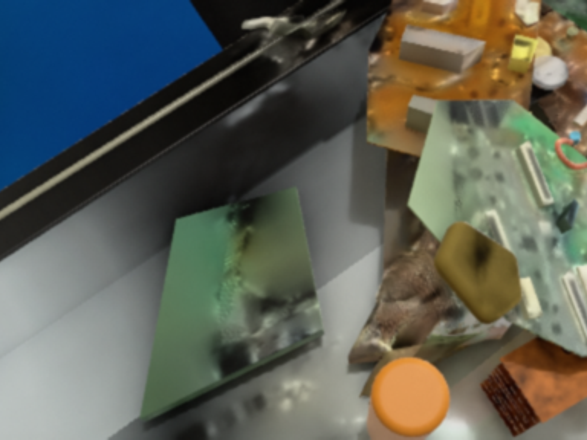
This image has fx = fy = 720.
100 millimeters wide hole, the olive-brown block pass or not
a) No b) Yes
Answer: b
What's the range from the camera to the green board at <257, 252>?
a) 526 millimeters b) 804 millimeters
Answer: a
